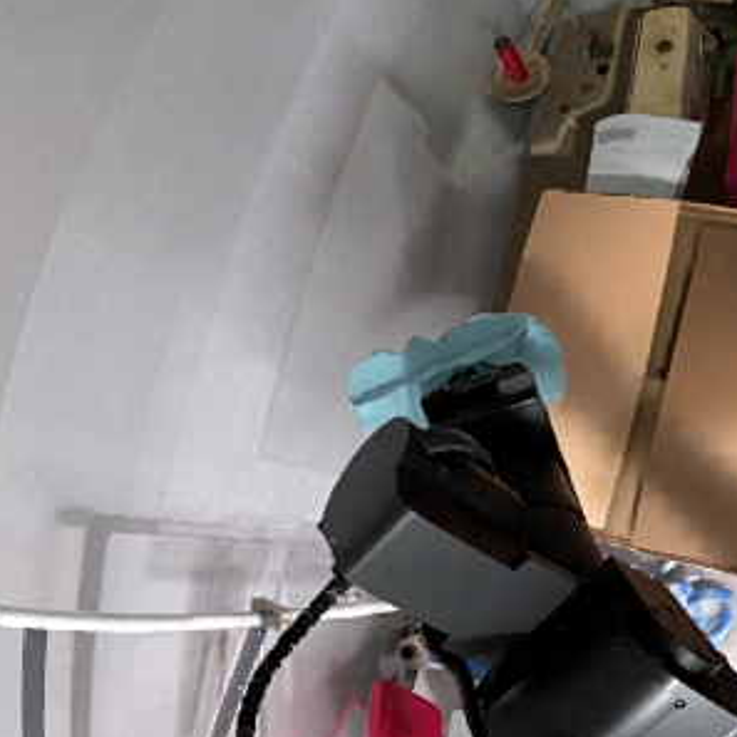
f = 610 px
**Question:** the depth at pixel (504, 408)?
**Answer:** Approx. 30.8 cm

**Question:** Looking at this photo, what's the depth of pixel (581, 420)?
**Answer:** Approx. 55.2 cm

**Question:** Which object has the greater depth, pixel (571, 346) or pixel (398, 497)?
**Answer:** Pixel (571, 346)

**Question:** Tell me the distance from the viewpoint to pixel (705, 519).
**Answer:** Approx. 46.3 cm

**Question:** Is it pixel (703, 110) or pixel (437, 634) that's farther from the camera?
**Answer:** Pixel (703, 110)

